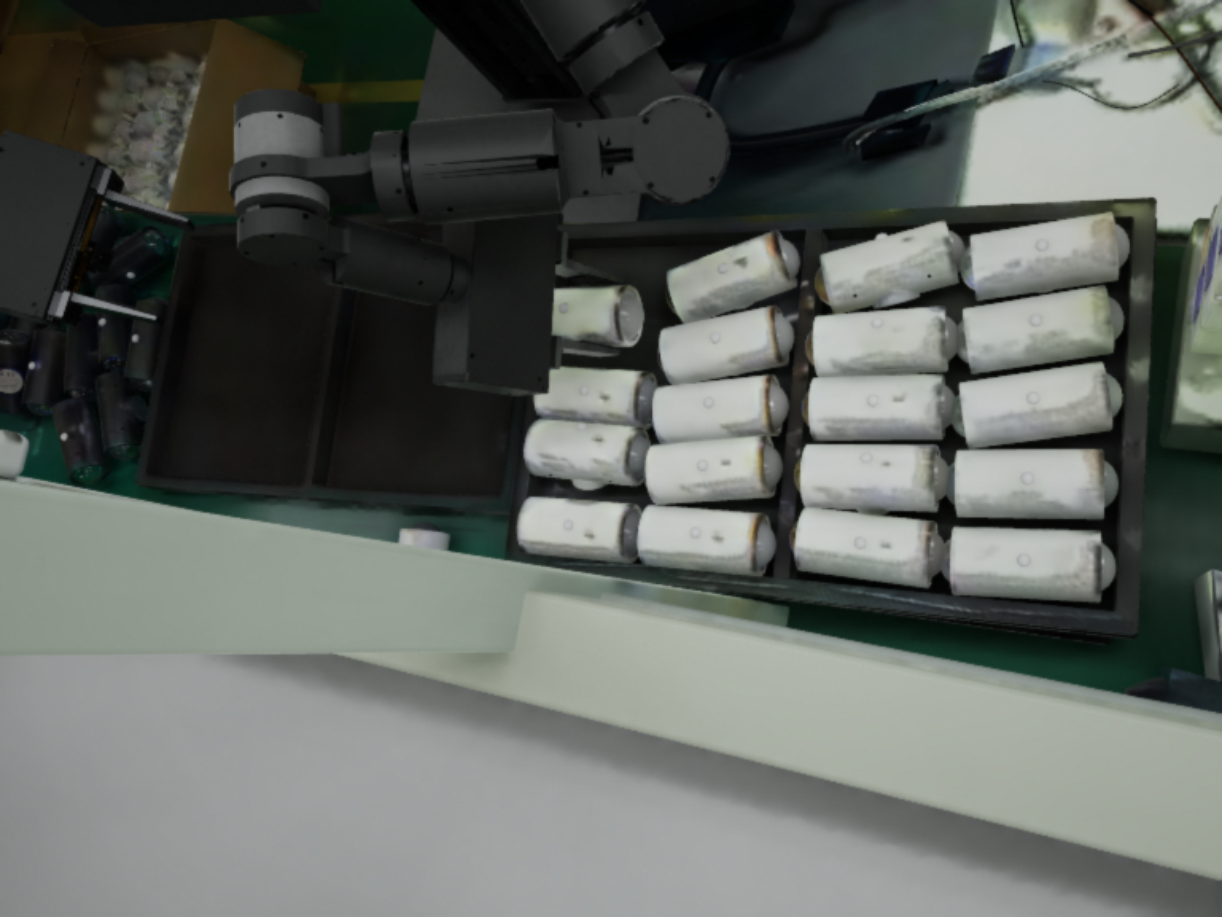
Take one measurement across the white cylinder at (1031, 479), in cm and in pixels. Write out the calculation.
Actual size ≈ 5.2 cm
Opposite edges: (1031, 448), (1031, 518)
Size in the image = 518 - 448 = 70 px
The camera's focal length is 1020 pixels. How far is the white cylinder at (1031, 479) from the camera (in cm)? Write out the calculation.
Depth = focal length · actual size / size in the image = 1020 · 5.2 / 70 = 75.8 cm
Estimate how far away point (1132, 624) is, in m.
0.740
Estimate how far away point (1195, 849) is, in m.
0.357
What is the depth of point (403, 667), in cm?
49.5
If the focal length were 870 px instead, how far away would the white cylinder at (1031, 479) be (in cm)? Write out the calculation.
Depth = focal length · actual size / size in the image = 870 · 5.2 / 70 = 64.6 cm
